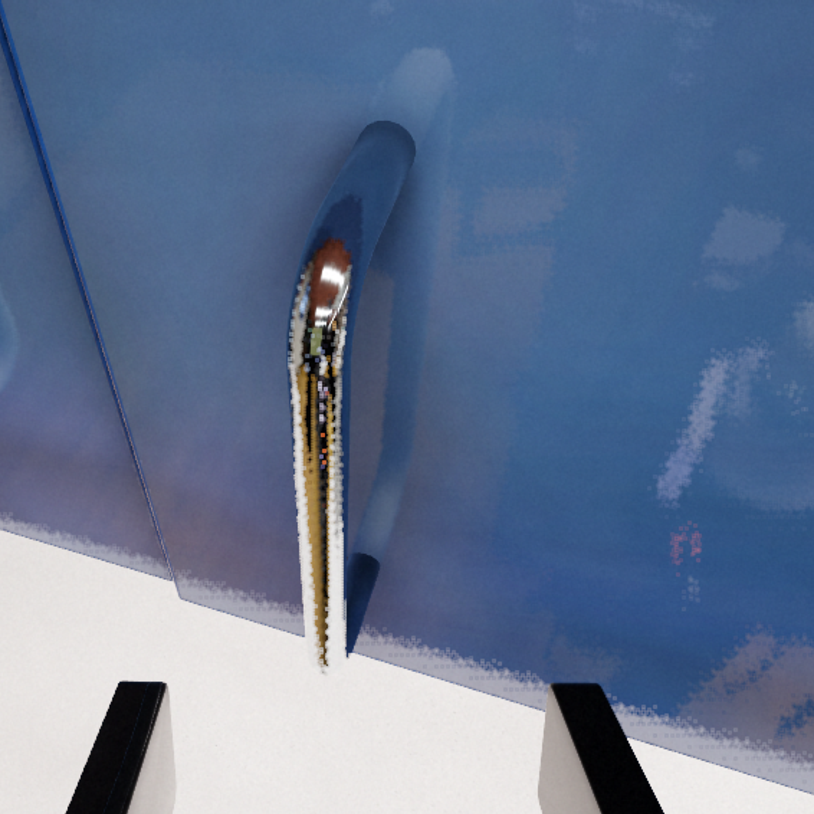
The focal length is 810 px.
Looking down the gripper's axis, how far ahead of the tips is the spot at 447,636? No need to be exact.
6 centimeters
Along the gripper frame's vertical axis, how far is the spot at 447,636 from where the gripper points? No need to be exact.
Down by 3 centimeters
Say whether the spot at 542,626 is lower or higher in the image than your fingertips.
Higher
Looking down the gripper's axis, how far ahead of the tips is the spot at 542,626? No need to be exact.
5 centimeters
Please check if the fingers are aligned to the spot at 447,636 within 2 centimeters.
No
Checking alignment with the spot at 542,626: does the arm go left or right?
Right
